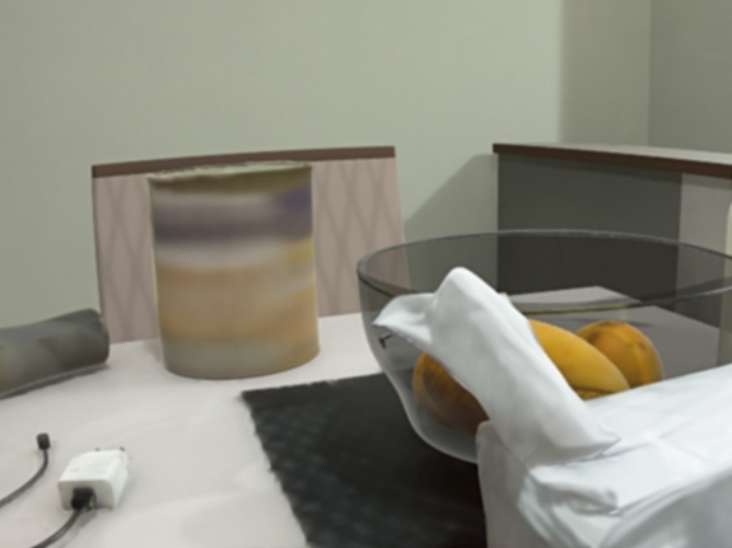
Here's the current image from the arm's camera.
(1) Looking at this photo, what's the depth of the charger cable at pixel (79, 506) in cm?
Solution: 45.4
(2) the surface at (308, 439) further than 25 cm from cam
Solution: Yes
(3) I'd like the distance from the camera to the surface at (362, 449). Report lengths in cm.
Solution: 54.7
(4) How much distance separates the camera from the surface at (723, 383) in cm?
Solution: 36.5
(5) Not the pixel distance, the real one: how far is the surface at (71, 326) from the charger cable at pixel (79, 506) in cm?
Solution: 32.1
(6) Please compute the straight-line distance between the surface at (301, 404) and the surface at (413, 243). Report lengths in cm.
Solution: 16.3
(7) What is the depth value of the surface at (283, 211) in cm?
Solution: 71.7
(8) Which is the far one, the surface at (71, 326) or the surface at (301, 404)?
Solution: surface at (71, 326)
